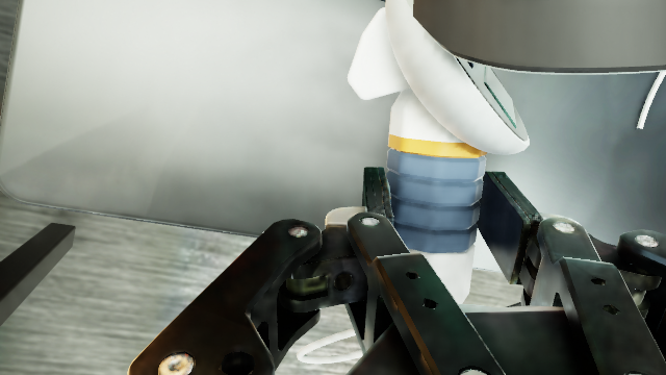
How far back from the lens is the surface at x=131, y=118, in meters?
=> The depth is 0.25 meters.
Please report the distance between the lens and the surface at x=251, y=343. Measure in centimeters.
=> About 8 centimeters from the camera.
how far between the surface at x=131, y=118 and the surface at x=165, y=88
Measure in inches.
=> Roughly 1 inch in a straight line.
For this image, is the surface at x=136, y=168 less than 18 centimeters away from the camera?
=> no
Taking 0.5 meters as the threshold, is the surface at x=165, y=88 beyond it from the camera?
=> no
